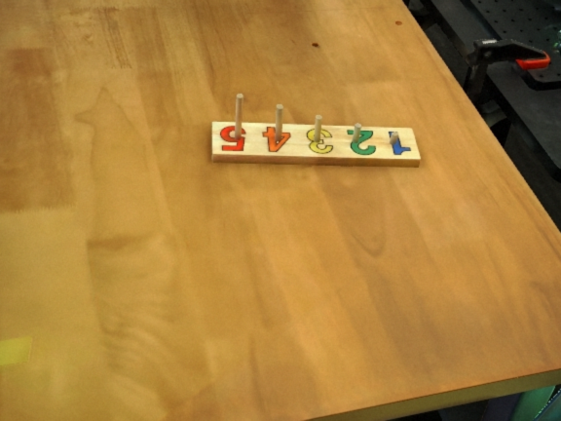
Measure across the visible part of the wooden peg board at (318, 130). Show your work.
Real size ≈ 21.5 cm
Endpoints: (211, 128), (413, 133)
Size in the image = √((413 − 211)² + (133 − 128)²) = 202 px
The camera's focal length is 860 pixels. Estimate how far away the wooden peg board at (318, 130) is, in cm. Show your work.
Depth = focal length × real size ÷ size in the image = 860 × 21.5 ÷ 202 = 91.5 cm
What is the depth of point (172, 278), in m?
0.75
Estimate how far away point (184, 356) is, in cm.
68.7
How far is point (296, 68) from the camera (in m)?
1.01
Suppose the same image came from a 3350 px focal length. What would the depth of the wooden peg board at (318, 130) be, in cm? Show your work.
Depth = focal length × real size ÷ size in the image = 3350 × 21.5 ÷ 202 = 356.6 cm
